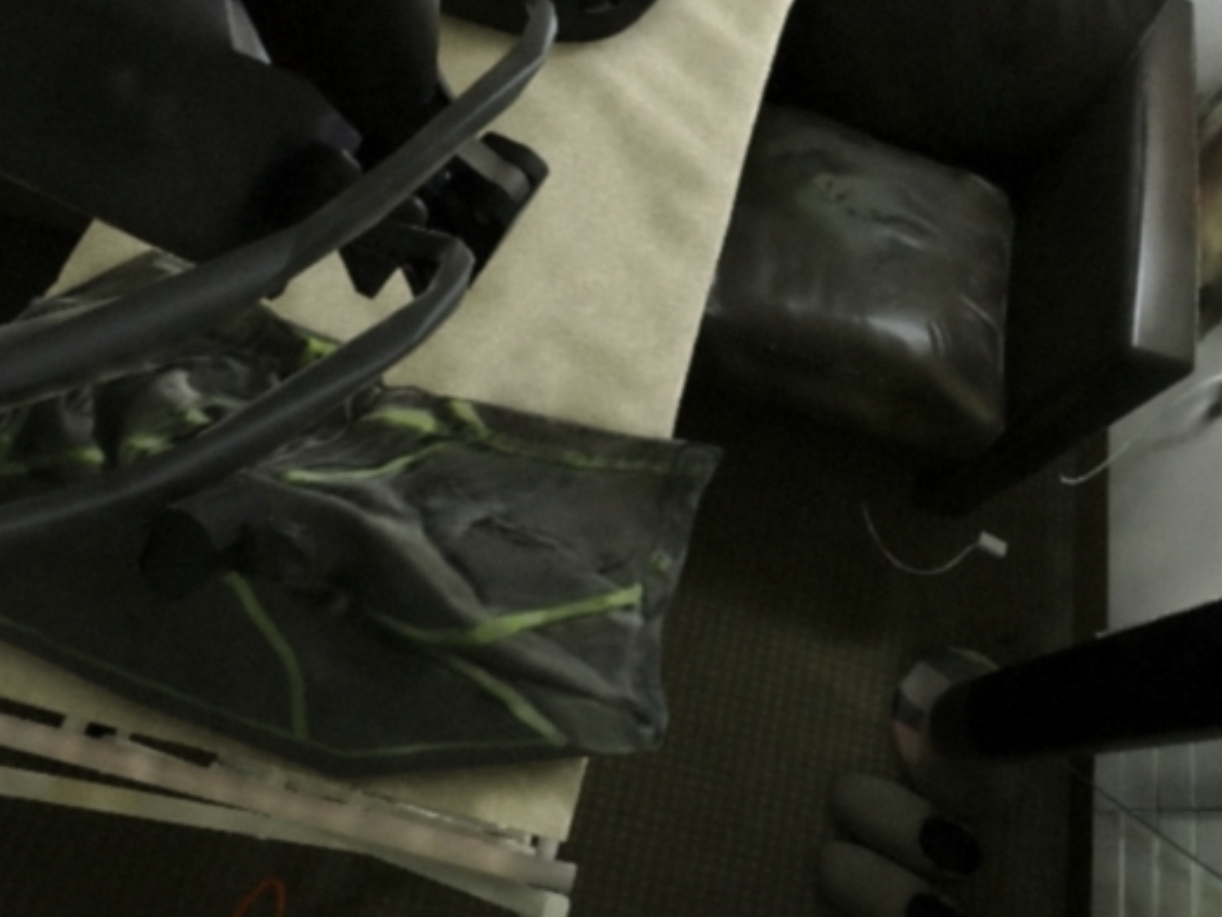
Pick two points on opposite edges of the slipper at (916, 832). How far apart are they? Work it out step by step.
Physical size: about 27.8 cm
Edges: (834, 787), (981, 869)
Apparent size = sqrt((981 - 834)^2 + (869 - 787)^2) = 168 px
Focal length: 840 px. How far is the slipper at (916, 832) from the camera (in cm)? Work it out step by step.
Depth = focal length * physical size / apparent size = 840 * 27.8 / 168 = 139.0 cm
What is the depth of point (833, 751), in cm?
148.3
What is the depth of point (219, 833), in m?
1.245
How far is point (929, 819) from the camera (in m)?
1.459
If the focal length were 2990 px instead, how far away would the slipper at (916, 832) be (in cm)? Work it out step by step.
Depth = focal length * physical size / apparent size = 2990 * 27.8 / 168 = 494.8 cm
